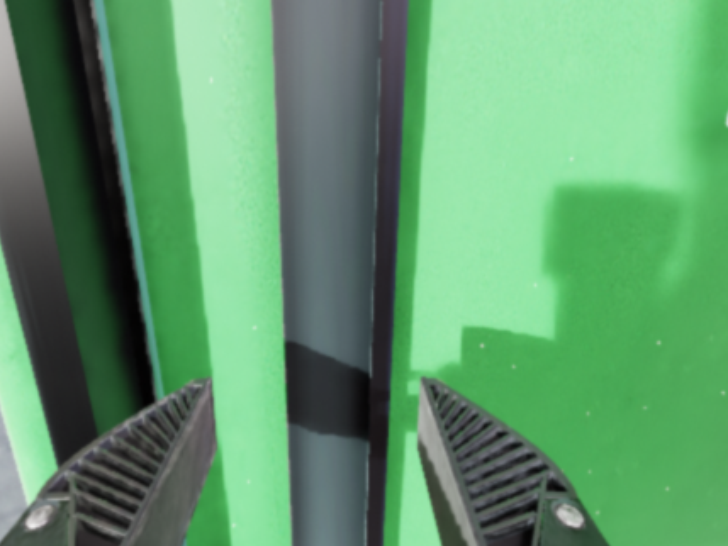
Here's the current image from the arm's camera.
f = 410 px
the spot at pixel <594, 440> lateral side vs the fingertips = Right.
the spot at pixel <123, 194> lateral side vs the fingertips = Left.
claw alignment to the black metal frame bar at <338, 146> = Right by 0.0 inches / up by 3.1 inches.
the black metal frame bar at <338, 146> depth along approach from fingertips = 1.5 inches.
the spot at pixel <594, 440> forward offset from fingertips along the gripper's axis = 3.0 inches.
